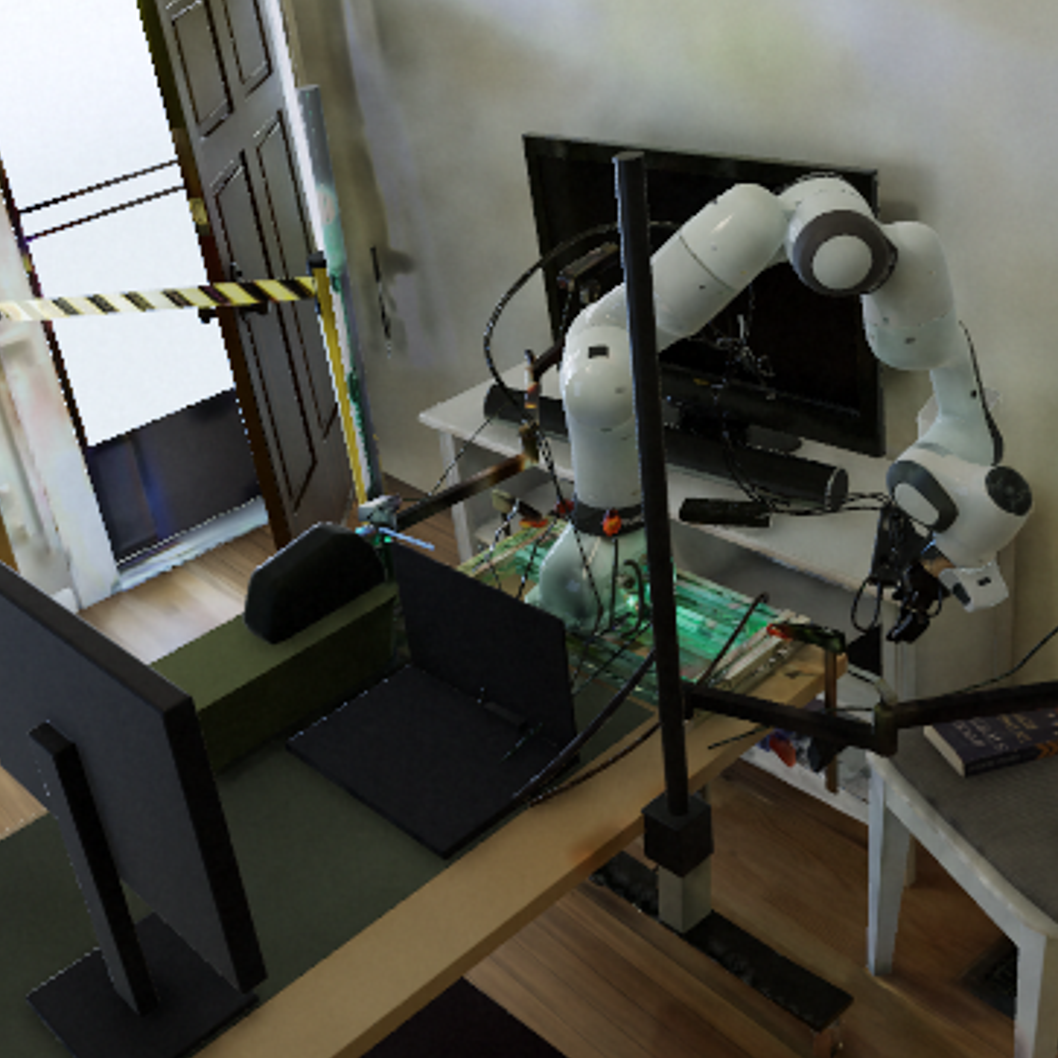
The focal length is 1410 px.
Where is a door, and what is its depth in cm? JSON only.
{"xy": [243, 158], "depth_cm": 336.2}
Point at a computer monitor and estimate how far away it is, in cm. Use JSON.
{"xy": [132, 995], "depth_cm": 147.5}
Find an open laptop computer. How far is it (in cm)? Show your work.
Location: (389, 756)
Edges: (395, 824), (513, 597)
Apparent size = sqrt((513 - 395)^2 + (824 - 597)^2) = 256 px
Actual size ≈ 30.9 cm
Depth = focal length * actual size / apparent size = 1410 * 30.9 / 256 = 170.2 cm
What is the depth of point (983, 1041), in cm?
219.3
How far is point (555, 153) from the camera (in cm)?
274.7
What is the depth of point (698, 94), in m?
2.65
